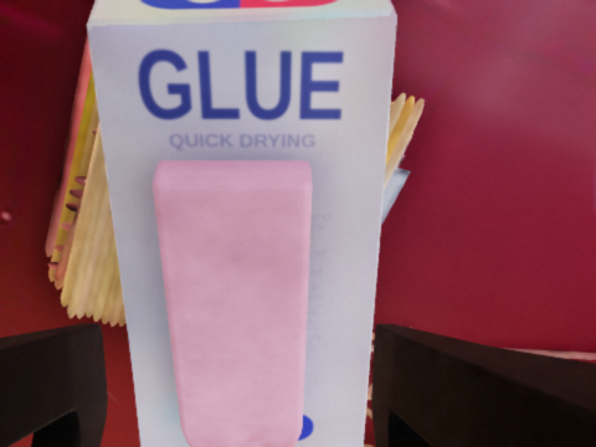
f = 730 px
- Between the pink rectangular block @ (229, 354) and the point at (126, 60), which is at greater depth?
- the pink rectangular block @ (229, 354)
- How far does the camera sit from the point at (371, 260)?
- ~124 mm
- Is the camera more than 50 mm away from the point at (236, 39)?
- yes
